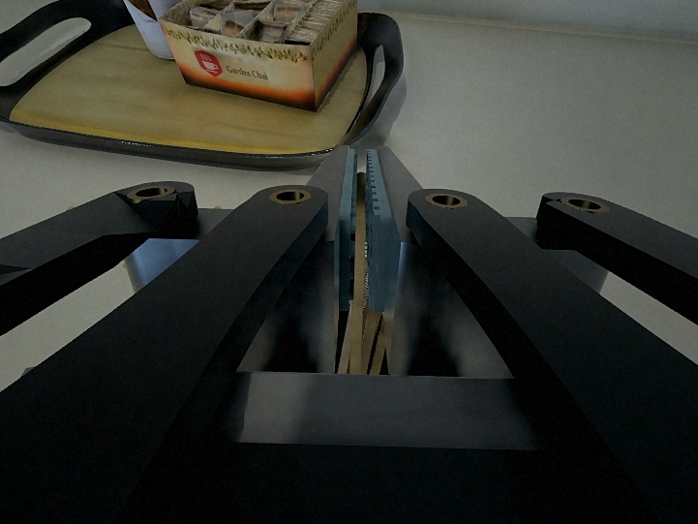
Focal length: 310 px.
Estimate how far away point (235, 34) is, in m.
0.34
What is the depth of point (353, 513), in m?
0.02
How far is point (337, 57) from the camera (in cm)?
35.5
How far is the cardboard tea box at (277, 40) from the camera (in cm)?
32.7
